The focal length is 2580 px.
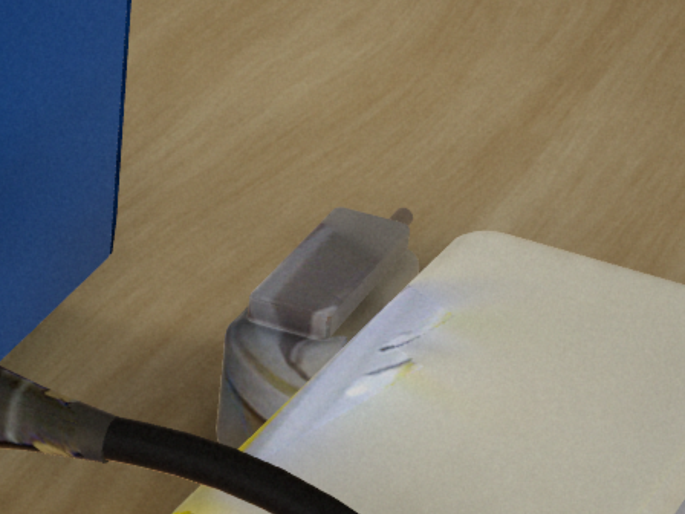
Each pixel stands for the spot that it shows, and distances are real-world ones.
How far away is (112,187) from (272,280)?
0.173 feet

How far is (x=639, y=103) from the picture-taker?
2.132 ft

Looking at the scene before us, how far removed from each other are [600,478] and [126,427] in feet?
0.265

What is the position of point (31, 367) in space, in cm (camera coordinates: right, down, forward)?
(-6.0, 2.1, 49.8)

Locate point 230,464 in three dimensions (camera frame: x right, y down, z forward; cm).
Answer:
(-1.5, 2.8, 35.2)

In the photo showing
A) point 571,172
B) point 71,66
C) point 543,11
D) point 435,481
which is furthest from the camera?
point 543,11

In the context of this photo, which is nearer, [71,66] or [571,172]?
[71,66]

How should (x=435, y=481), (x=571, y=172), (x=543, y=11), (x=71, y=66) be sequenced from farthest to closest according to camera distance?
(x=543, y=11)
(x=571, y=172)
(x=71, y=66)
(x=435, y=481)

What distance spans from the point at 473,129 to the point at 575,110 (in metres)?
0.032

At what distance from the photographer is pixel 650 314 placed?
448mm

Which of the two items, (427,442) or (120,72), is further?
(120,72)

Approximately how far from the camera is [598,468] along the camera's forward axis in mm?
399

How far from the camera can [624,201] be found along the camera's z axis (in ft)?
1.955

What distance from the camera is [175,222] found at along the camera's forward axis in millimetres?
562

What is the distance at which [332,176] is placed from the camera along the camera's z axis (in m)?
0.591

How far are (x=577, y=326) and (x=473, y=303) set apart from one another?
1.8 cm

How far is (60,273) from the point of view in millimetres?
491

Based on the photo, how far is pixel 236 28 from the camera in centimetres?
66.7

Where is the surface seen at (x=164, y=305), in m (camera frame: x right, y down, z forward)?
(-0.036, 0.010, 0.527)

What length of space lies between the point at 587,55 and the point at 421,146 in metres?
0.082

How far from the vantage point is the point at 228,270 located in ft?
1.785

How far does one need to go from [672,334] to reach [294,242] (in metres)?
0.136

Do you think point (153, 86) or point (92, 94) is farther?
point (153, 86)
